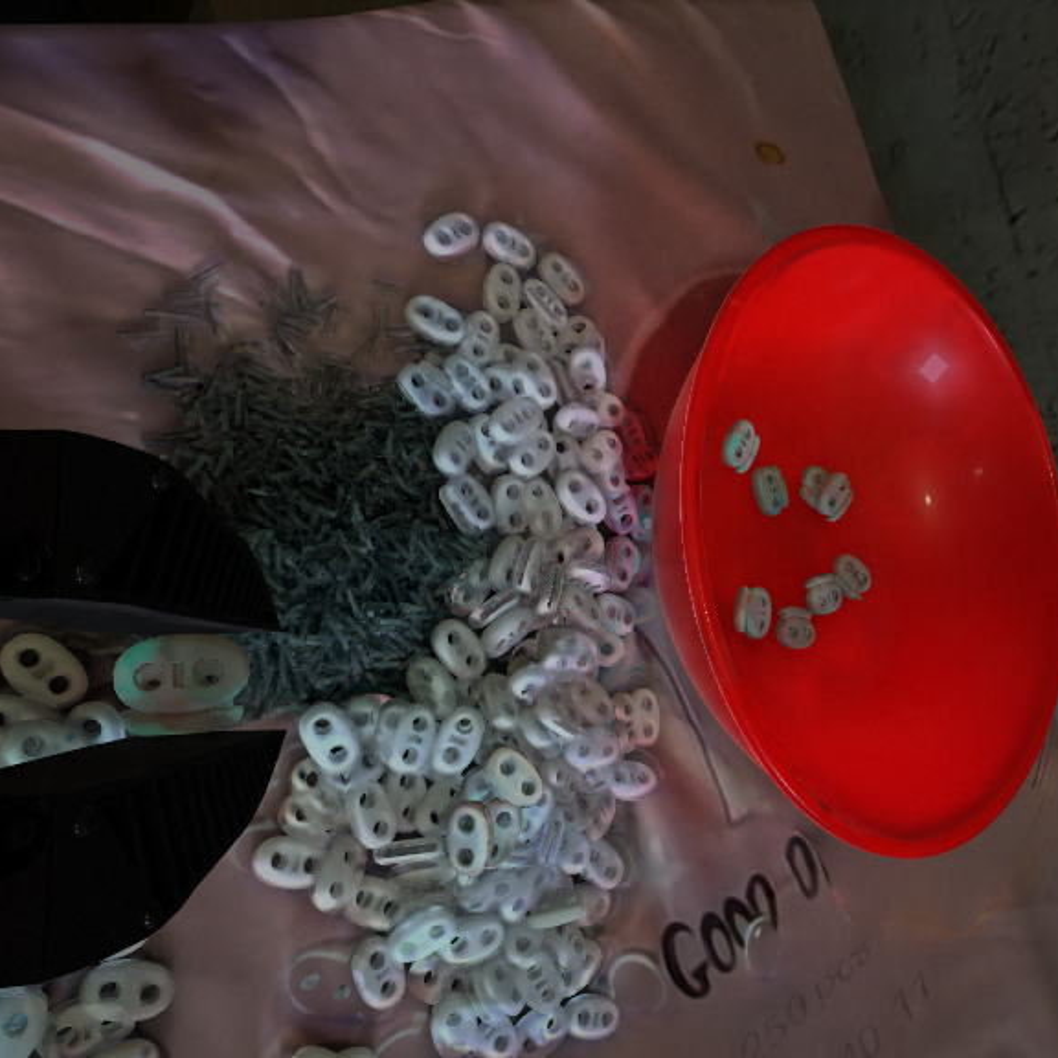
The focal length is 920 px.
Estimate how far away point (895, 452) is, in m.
0.474
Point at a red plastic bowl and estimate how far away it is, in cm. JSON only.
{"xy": [968, 546], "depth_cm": 47.6}
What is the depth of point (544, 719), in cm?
31.5
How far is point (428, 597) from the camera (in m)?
0.308
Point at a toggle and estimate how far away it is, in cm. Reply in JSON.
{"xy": [195, 660], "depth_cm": 17.3}
